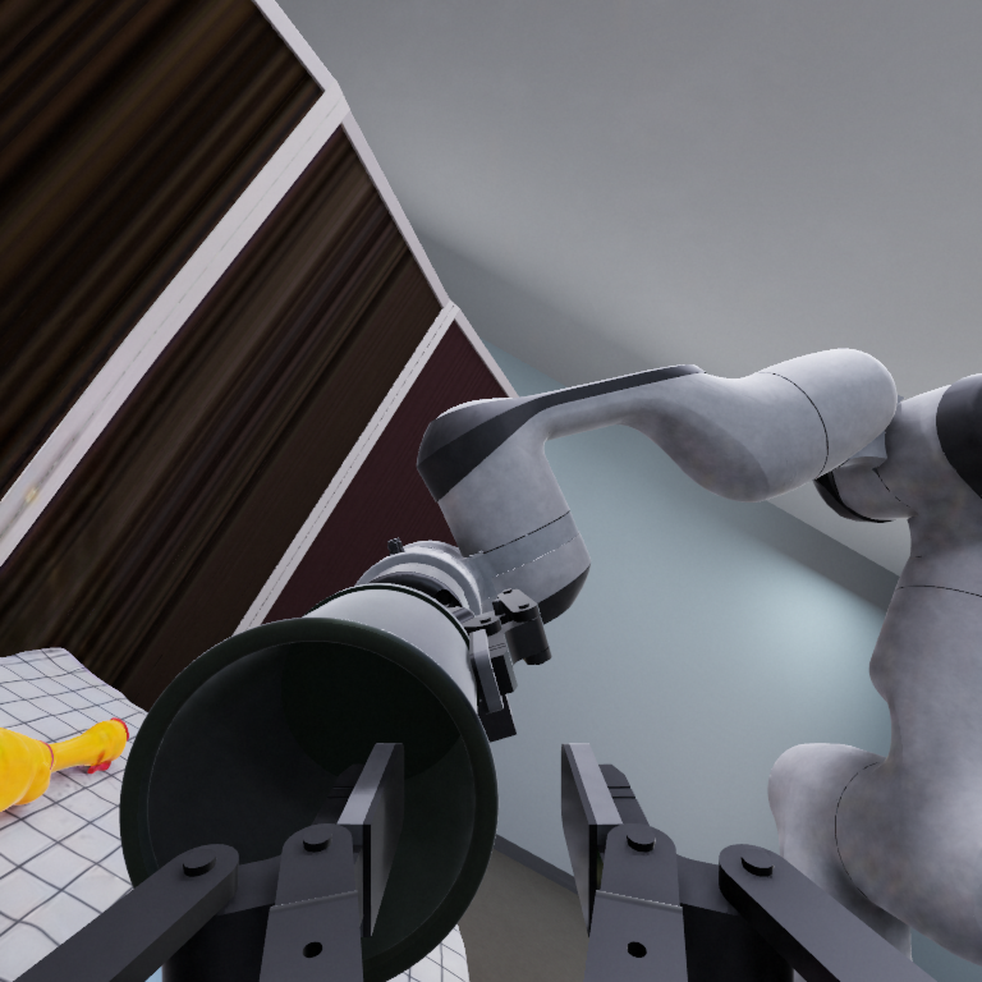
The surface at column 414, row 872 sits 4 cm from the gripper's fingertips.
The forward offset of the surface at column 296, row 710 from the gripper's fingertips along the approach axis is 8 cm.
In the wrist camera view, aligning the jaws with the surface at column 642, row 411 takes a move of 13 cm to the right and 14 cm up.
